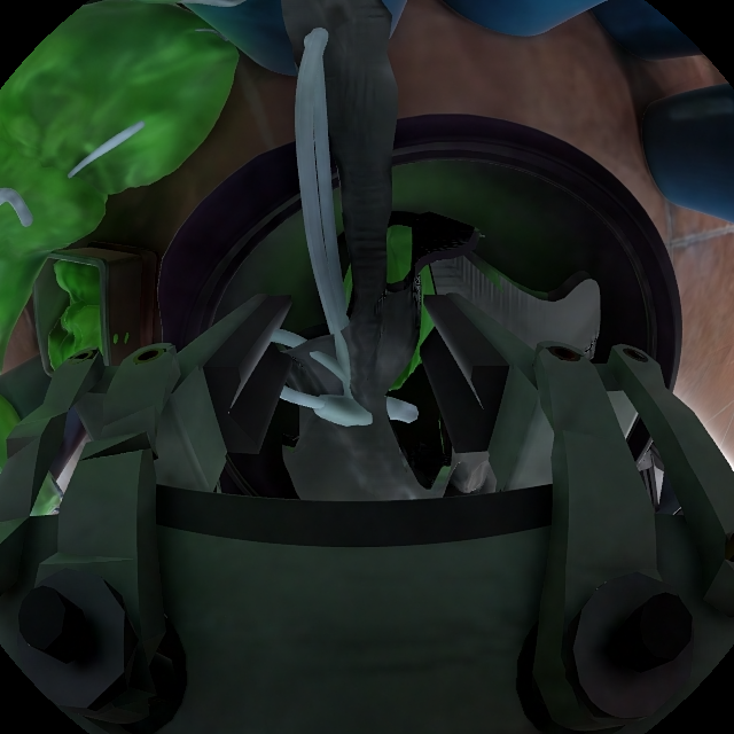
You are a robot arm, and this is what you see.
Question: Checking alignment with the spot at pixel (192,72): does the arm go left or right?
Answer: left

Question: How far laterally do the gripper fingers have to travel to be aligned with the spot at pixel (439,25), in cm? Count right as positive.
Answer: 10.2

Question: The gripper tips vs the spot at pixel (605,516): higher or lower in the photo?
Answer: higher

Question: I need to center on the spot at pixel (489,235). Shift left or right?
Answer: right

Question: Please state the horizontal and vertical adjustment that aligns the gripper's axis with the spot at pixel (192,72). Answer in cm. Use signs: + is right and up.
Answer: (-16.6, 20.9)

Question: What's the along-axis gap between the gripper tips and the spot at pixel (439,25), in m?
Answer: 0.303

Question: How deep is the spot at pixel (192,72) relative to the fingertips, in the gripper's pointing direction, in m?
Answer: 0.201

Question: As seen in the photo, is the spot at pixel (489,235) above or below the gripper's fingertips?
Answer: above

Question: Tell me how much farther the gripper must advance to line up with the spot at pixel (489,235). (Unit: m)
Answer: 0.190

